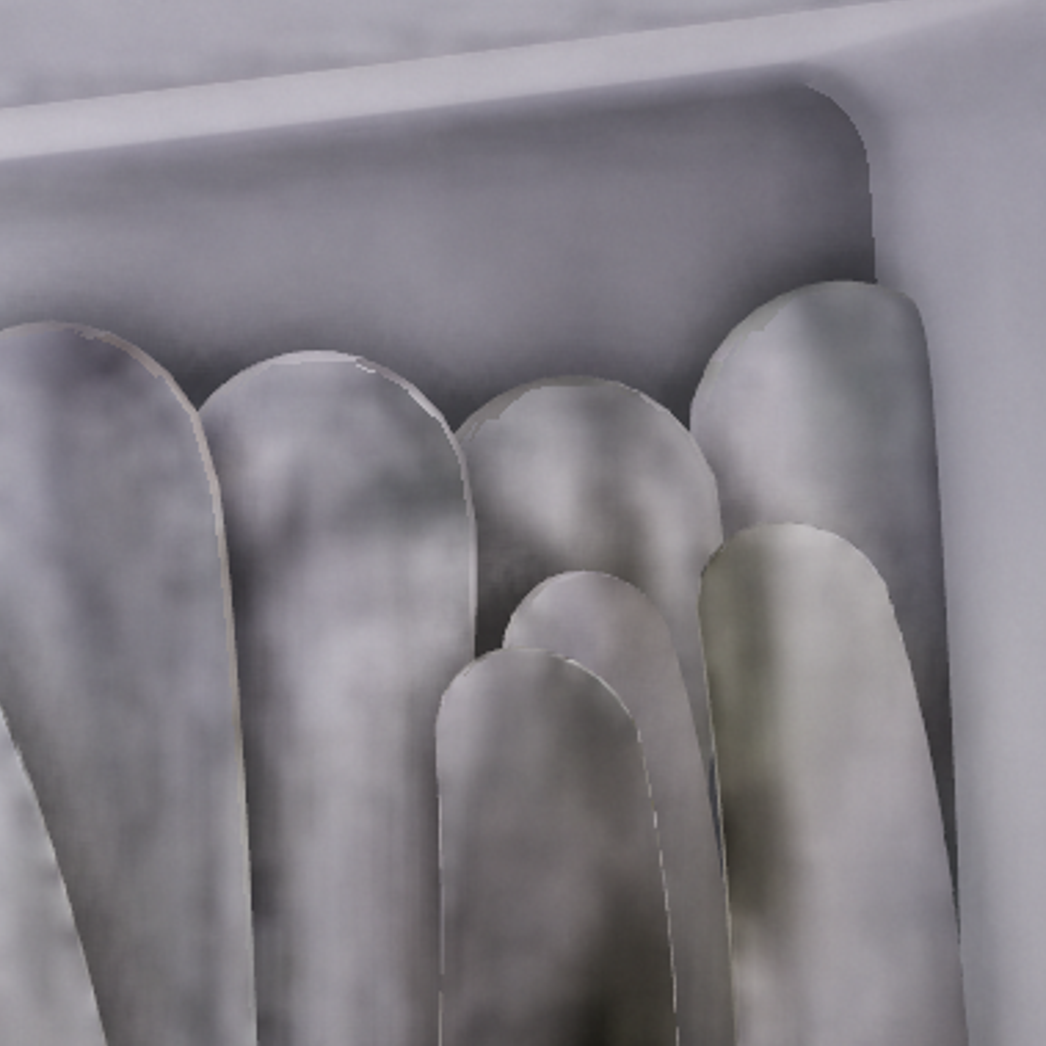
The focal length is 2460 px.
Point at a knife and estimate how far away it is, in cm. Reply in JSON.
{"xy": [575, 920], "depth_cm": 16.3}
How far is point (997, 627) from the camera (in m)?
0.17
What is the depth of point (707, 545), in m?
0.17
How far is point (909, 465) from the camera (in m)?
0.17
